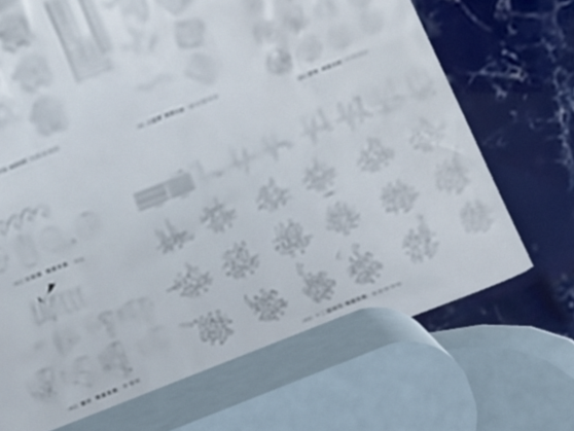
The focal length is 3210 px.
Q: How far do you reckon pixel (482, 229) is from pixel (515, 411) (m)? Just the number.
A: 0.60
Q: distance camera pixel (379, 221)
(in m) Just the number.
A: 1.64
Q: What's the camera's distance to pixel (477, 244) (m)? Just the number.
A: 1.64
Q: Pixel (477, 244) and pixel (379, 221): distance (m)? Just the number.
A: 0.05
